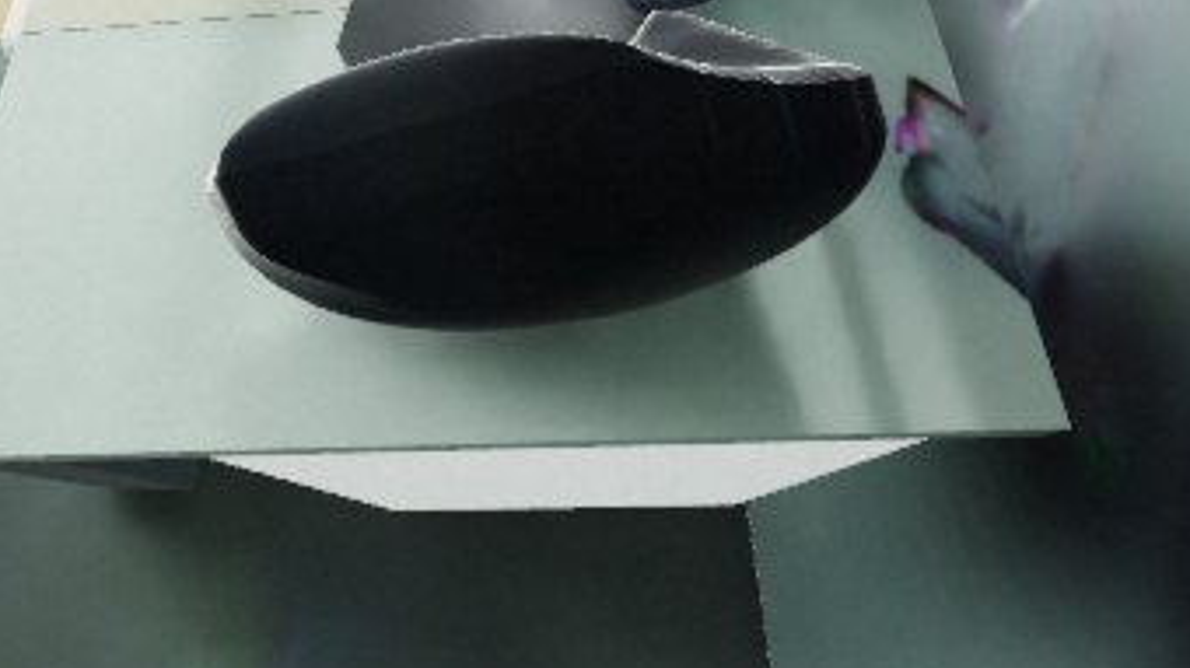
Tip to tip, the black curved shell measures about 30.6 cm.
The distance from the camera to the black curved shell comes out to 27.9 cm.
